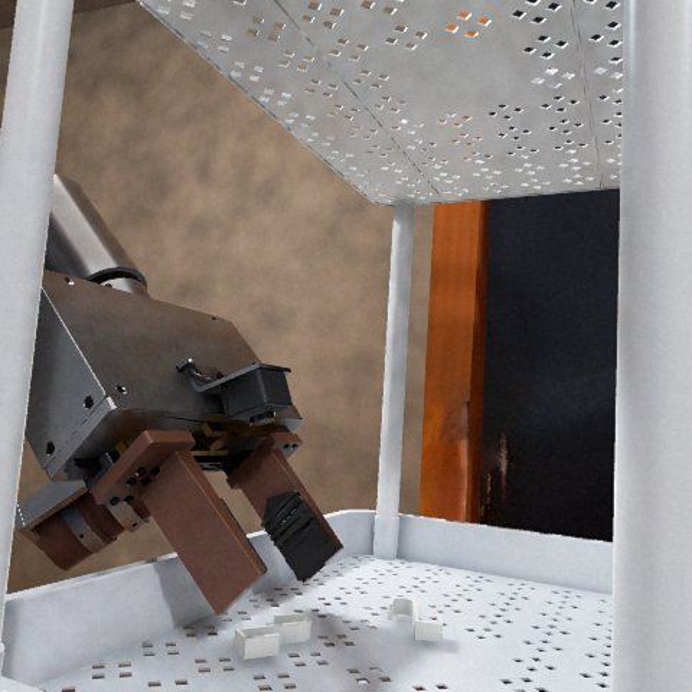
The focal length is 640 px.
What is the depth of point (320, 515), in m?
0.31
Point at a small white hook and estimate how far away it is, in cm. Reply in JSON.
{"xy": [244, 645], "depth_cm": 26.2}
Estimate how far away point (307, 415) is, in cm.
176.1
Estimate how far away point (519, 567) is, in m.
0.44
